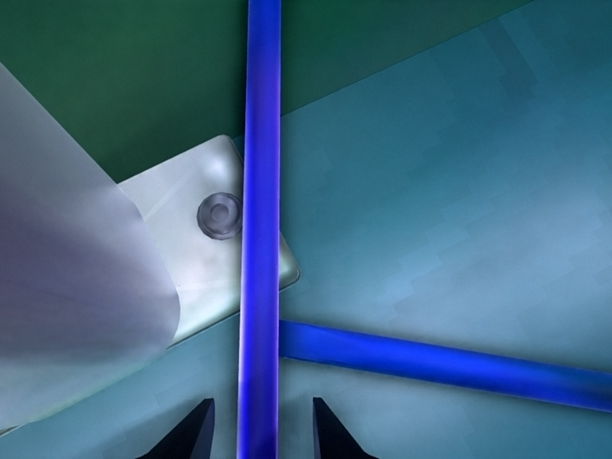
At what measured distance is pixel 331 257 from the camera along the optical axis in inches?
5.24

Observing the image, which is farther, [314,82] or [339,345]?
[314,82]

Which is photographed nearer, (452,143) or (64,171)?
(64,171)

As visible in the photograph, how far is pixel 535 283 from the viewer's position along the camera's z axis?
0.438 feet

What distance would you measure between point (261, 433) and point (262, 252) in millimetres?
37

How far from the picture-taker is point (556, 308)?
0.13 metres

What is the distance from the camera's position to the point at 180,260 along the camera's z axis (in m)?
0.13

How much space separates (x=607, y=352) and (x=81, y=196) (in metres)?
0.12

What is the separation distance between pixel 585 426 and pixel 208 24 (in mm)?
136

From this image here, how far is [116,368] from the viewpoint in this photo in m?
0.10

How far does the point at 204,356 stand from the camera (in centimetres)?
12.7

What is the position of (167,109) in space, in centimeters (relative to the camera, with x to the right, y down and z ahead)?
(-3.6, -3.1, 14.0)

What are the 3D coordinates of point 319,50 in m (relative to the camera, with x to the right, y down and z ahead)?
(0.003, -0.048, 0.146)

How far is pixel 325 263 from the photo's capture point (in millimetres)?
133

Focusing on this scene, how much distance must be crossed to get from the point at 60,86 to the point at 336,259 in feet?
0.28

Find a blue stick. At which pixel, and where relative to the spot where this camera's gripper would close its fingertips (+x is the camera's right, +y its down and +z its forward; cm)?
[261, 227], offset (-0.1, -3.9, 0.3)

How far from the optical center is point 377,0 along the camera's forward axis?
0.490ft

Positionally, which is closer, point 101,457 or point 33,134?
point 33,134
